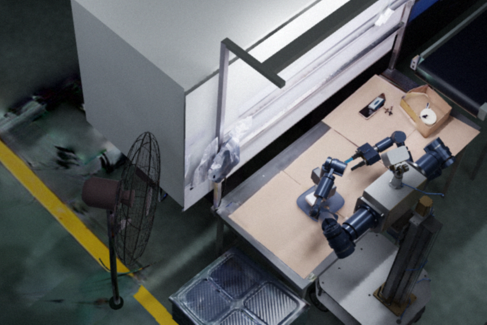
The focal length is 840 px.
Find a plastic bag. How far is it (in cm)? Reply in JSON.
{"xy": [206, 169], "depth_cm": 427.5}
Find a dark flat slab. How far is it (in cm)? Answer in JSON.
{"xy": [367, 114], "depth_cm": 513.1}
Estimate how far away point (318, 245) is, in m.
4.565
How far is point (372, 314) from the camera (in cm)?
466.9
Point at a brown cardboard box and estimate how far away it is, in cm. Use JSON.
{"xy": [442, 111], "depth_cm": 515.6}
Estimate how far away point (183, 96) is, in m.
3.822
